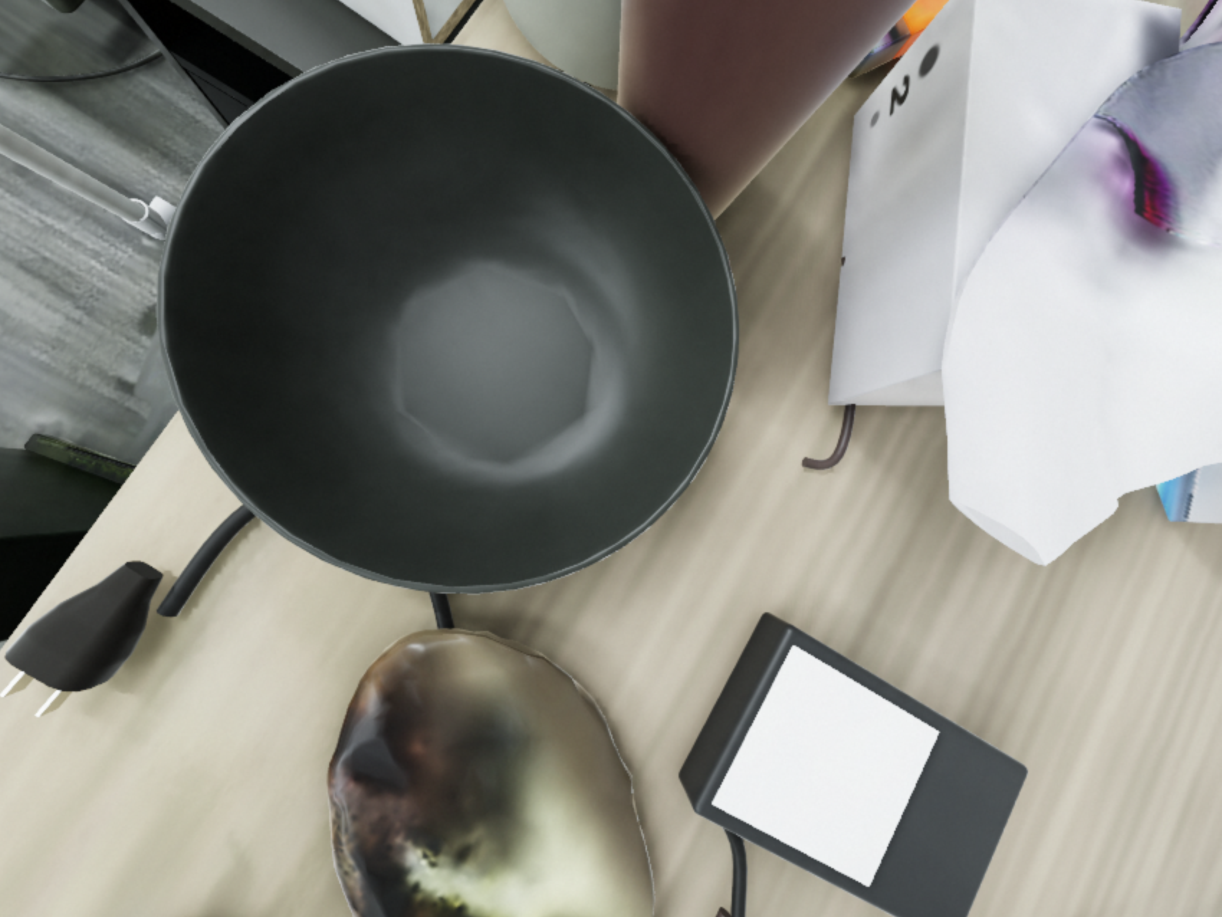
Input: Please work out how wide the power brick is. A rough figure will do.
Output: 8 cm
Input: Does the width of the black bowl near (476,398) exceed 8.9 cm?
Output: yes
Input: How much does the power brick measure along its longest side? A rough figure will do.
Output: 14 cm
Input: Give the depth of the black bowl near (476,398) relative to the camera. A rough figure will do.
Output: 19 cm
